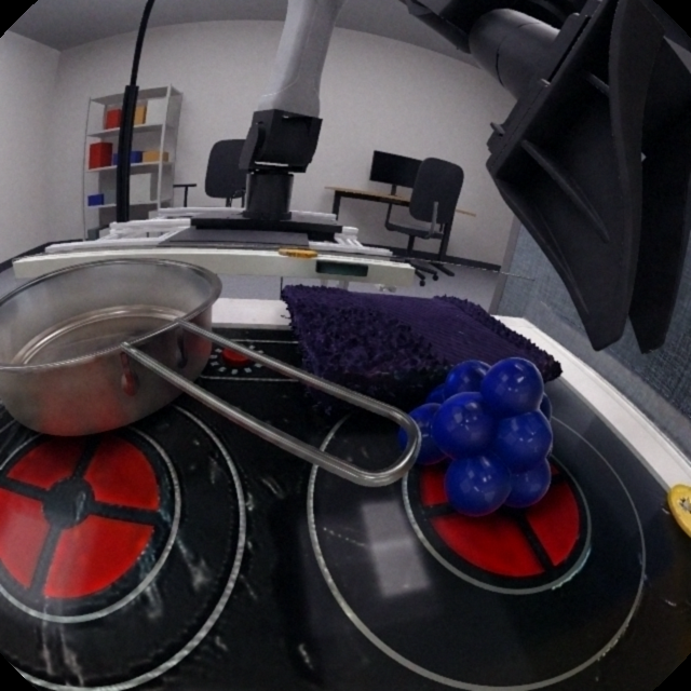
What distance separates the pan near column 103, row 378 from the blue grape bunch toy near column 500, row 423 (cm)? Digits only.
9.7
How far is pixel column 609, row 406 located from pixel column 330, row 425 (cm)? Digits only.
15.0
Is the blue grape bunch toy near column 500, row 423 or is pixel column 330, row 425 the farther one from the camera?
pixel column 330, row 425
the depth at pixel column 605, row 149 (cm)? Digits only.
6.7
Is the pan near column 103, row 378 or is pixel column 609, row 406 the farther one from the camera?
pixel column 609, row 406
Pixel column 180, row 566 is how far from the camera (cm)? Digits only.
4.7
